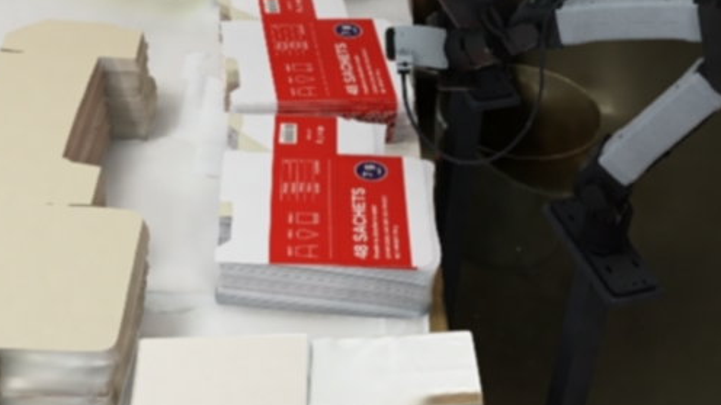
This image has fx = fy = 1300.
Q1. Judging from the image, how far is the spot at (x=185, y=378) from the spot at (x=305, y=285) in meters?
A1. 0.45

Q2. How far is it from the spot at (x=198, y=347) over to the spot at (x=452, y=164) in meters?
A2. 1.04

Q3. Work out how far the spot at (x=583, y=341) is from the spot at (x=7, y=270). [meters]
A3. 0.80

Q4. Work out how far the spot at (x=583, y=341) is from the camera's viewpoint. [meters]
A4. 1.83

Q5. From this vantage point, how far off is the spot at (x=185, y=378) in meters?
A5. 1.17

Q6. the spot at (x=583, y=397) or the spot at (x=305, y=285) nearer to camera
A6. spot at (x=305, y=285)

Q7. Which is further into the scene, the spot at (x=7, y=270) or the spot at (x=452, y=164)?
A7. spot at (x=452, y=164)

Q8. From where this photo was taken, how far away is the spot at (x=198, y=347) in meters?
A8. 1.20

